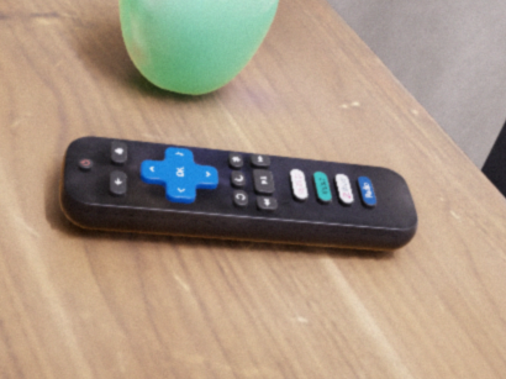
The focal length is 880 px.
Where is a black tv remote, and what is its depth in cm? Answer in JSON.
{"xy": [199, 201], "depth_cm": 33.0}
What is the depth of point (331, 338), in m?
0.325
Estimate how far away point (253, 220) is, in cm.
33.3
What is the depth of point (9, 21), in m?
0.414
